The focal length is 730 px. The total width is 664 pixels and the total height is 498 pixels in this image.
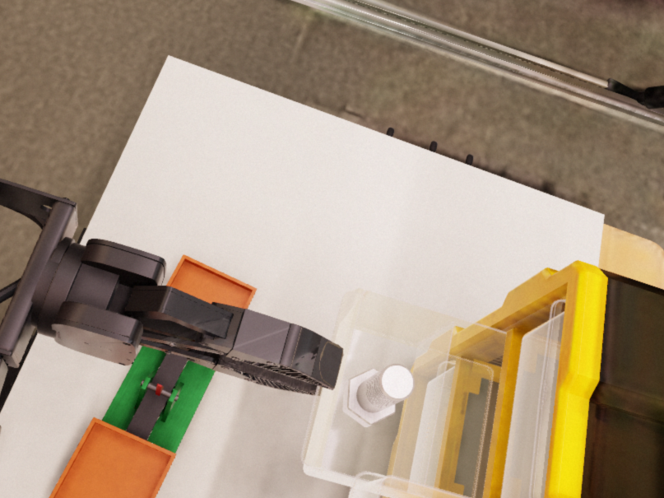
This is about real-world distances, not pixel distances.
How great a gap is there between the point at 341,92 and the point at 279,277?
0.885 meters

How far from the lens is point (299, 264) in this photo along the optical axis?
70.3 cm

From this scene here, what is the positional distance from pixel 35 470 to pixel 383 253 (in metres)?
0.356

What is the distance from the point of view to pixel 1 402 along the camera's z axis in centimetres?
95.4

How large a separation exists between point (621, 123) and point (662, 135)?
106 millimetres

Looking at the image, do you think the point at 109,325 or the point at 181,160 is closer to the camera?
the point at 109,325

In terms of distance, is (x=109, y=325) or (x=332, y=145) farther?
(x=332, y=145)

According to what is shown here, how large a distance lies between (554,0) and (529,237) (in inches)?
45.97

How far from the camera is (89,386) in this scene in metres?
0.628

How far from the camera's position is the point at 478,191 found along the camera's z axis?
2.534 ft

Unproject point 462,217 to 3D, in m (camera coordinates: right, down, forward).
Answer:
(0.137, -0.033, 0.758)

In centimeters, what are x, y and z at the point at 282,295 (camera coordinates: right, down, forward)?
(-4.6, 4.3, 69.0)

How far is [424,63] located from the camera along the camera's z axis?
61.94 inches

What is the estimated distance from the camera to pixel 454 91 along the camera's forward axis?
156.5 centimetres

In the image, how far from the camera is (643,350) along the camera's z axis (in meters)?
0.390

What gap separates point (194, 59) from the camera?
1.456 meters

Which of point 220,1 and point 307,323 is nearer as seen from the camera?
point 307,323
